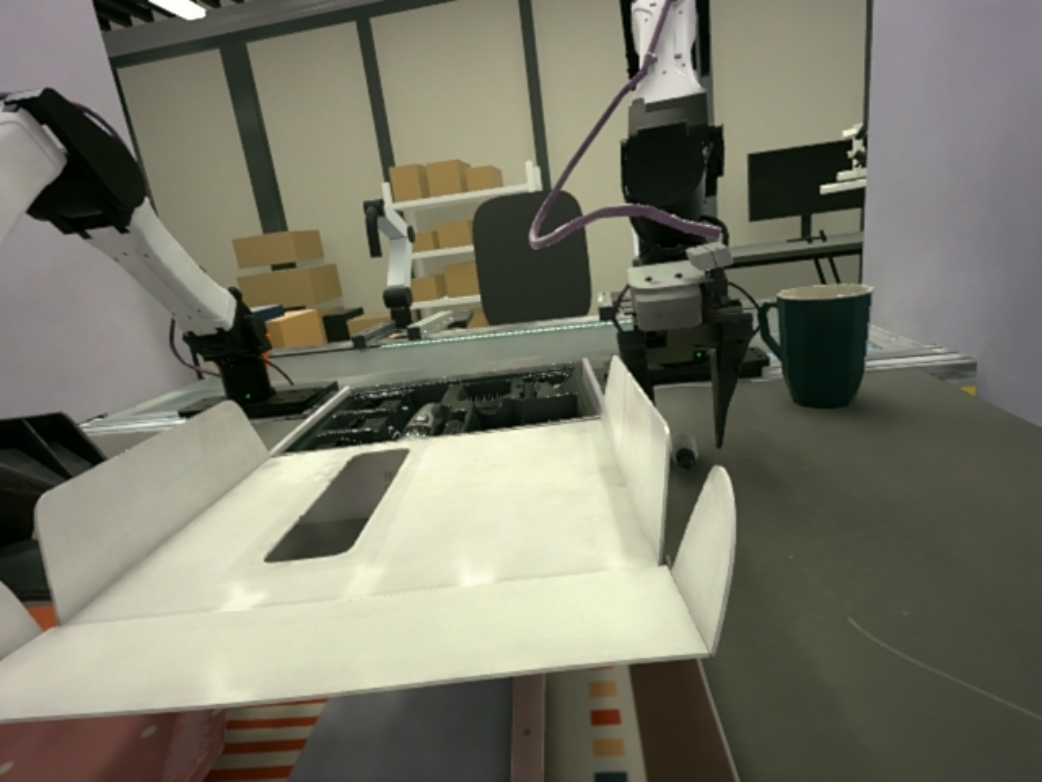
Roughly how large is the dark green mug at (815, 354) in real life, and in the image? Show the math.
Physical size ≈ 13.1 cm
Opposite edges: (815, 285), (815, 408)
Size in pixels = 408 - 285 = 123 px
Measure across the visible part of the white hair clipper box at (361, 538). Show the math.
Physical size ≈ 29.8 cm
Opposite edges: (45, 572), (734, 498)
Size in pixels = √((734 - 45)² + (572 - 498)²) = 693 px
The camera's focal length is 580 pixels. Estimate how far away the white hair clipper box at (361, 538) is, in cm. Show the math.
Distance from the camera = focal length × physical size / size in pixels = 580 × 29.8 / 693 = 24.9 cm
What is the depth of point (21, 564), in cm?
33.2
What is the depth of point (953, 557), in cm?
32.3
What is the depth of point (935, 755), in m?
0.214
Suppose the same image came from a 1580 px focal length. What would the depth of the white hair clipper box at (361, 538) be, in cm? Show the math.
Distance from the camera = focal length × physical size / size in pixels = 1580 × 29.8 / 693 = 67.9 cm
